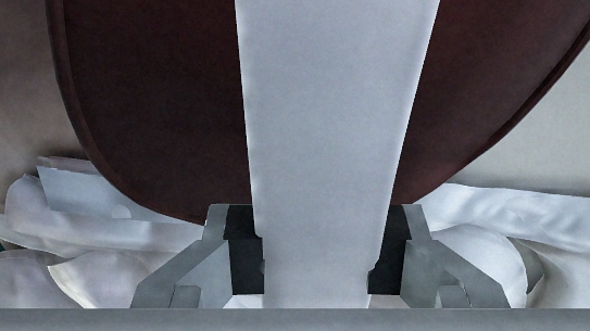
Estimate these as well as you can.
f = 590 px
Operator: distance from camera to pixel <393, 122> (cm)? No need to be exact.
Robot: ~10 centimeters
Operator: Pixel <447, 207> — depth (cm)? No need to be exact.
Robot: ~36 centimeters
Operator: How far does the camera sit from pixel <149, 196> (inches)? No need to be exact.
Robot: ~10 inches
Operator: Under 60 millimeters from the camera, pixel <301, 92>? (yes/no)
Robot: no
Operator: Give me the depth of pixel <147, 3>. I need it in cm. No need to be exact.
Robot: ~16 centimeters
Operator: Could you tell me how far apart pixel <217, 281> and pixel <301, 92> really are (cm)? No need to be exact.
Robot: ~6 centimeters
